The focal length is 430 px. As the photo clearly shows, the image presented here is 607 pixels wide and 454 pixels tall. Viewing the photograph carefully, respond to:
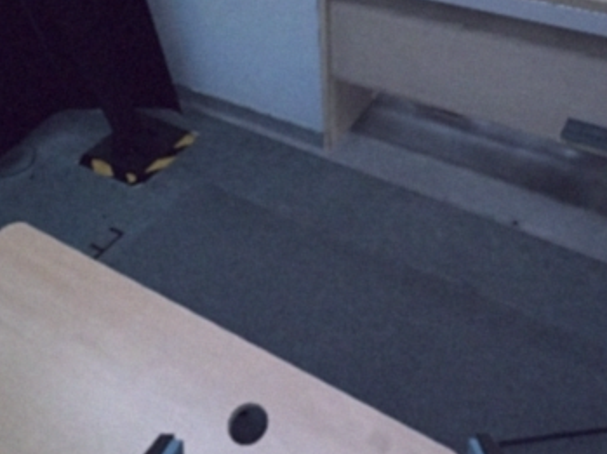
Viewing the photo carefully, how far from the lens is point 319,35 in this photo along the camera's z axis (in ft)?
4.60

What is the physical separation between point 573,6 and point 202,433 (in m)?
1.14

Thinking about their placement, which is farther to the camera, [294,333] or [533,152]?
[533,152]

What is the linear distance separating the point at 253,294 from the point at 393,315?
43.4cm

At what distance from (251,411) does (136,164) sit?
3.592 ft

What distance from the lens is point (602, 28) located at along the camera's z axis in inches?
36.88

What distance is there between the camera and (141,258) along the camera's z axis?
146.2 centimetres

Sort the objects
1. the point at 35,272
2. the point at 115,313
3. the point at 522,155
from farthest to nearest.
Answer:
the point at 522,155, the point at 35,272, the point at 115,313

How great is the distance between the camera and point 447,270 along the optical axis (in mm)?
1330

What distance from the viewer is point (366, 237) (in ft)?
4.73

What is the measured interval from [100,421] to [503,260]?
120.5cm

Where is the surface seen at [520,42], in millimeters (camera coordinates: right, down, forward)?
(579, -489, 1089)

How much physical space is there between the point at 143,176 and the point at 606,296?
5.428ft

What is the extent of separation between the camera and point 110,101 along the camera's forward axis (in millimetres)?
1607

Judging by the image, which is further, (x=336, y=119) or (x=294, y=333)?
(x=336, y=119)

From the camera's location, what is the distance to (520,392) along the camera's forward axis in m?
1.07

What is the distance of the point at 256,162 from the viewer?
5.667 feet

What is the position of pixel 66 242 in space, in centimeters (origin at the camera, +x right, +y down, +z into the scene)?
(-79.1, 5.4, 153.1)

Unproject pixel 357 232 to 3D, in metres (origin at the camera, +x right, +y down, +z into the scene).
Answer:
(0.190, 0.019, 1.460)

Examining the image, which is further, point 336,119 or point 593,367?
point 336,119

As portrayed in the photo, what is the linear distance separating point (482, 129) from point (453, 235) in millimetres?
624

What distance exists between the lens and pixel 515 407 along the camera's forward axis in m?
1.05

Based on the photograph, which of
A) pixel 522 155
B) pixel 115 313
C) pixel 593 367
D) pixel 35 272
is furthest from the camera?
pixel 522 155
